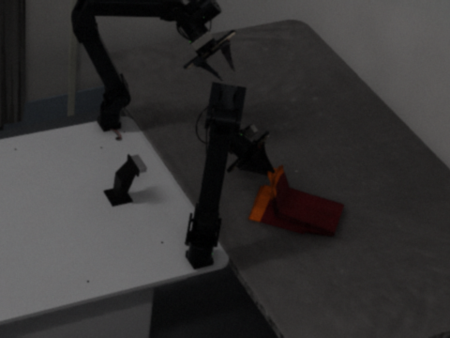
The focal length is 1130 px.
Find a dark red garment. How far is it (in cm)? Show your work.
Pixel: (311, 218)
Endpoints: (258, 190), (339, 217)
Size in pixels = √((339 - 258)² + (217 - 190)²) = 85 px
Physical size ≈ 23.3 cm
Distance = focal length × physical size / size in pixels = 1130 × 23.3 / 85 = 309.8 cm
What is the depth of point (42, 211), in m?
2.982
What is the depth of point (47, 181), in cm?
308.0
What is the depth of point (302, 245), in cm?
297.1
